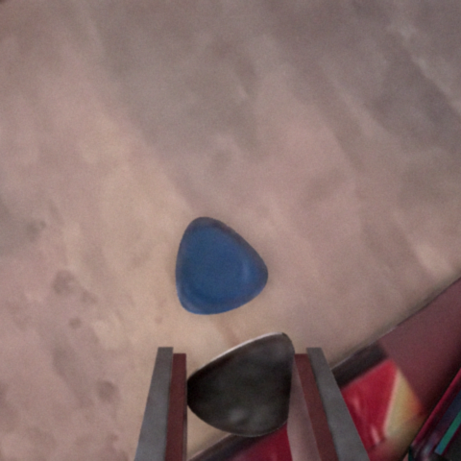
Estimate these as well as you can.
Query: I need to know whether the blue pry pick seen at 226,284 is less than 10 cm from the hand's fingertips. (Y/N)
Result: Y
